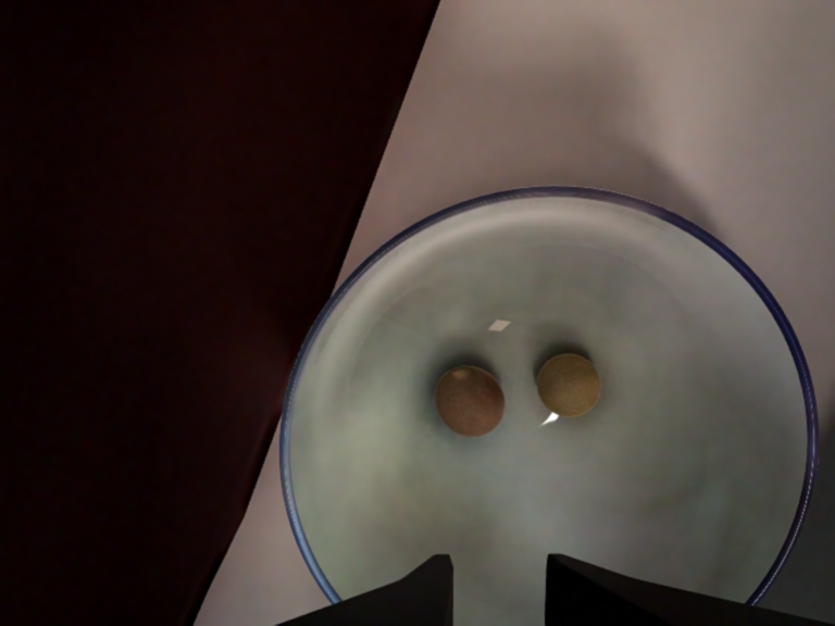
Q: Which way should you move, and how far in each direction, so you point directly at pixel (11, 249)? Round it. Write numbers in words.
A: Fifteen centimetres left / four centimetres up.
Q: Which way should you move, and how far in each direction, so you point directly at pixel (234, 24)? Round it. Write numbers in words.
A: Seven centimetres left / eleven centimetres up.
Q: Which way should you move, and how far in each direction, so you point directly at pixel (388, 225)? Round it. Write numbers in words.
A: Two centimetres left / four centimetres up.
